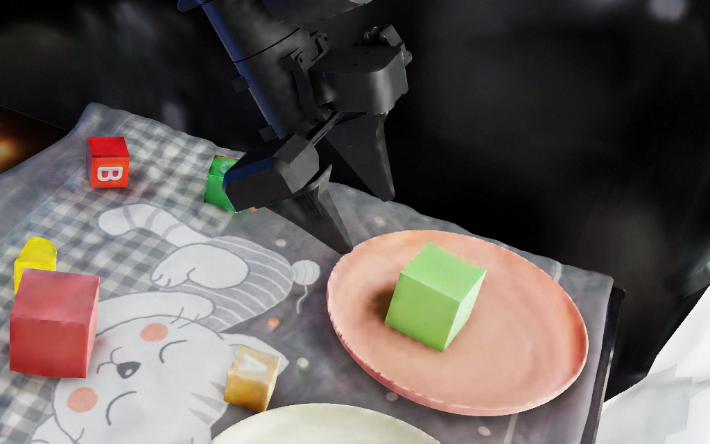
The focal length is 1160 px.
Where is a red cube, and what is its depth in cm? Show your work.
Position in the image: (63, 324)
Edge pixels: (46, 376), (59, 272)
Size in the image = √((59 − 46)² + (376 − 272)²) = 105 px
Physical size ≈ 7.0 cm
Distance = focal length × physical size / size in the image = 1160 × 7.0 / 105 = 77.3 cm
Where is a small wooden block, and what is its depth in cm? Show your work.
Position in the image: (249, 380)
Edge pixels: (243, 406), (260, 351)
Size in the image = √((260 − 243)² + (406 − 351)²) = 58 px
Physical size ≈ 3.8 cm
Distance = focal length × physical size / size in the image = 1160 × 3.8 / 58 = 76.0 cm
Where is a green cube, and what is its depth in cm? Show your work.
Position in the image: (428, 292)
Edge pixels: (413, 337), (454, 254)
Size in the image = √((454 − 413)² + (337 − 254)²) = 93 px
Physical size ≈ 7.0 cm
Distance = focal length × physical size / size in the image = 1160 × 7.0 / 93 = 87.3 cm
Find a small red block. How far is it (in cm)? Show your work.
Position in the image: (103, 169)
Edge pixels: (107, 136), (107, 187)
Size in the image = 187 − 136 = 51 px
Physical size ≈ 4.2 cm
Distance = focal length × physical size / size in the image = 1160 × 4.2 / 51 = 95.5 cm
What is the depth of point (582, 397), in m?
0.843
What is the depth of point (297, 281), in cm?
89.5
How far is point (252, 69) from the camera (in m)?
0.812
